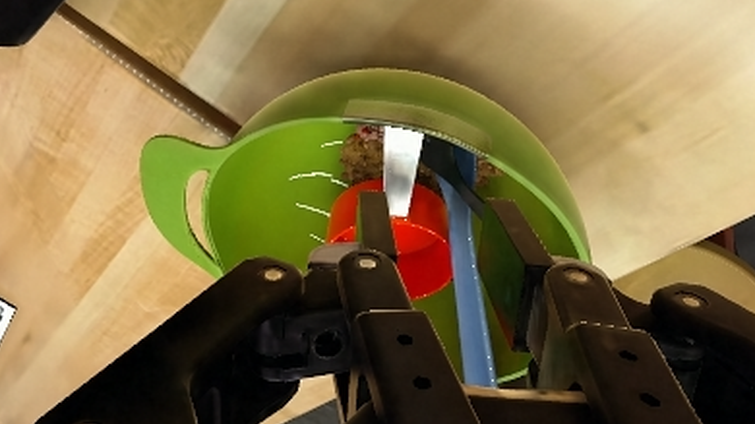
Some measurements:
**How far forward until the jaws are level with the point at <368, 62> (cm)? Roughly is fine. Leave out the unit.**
18

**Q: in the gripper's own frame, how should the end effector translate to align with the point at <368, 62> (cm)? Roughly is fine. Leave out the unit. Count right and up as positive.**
-1, +1

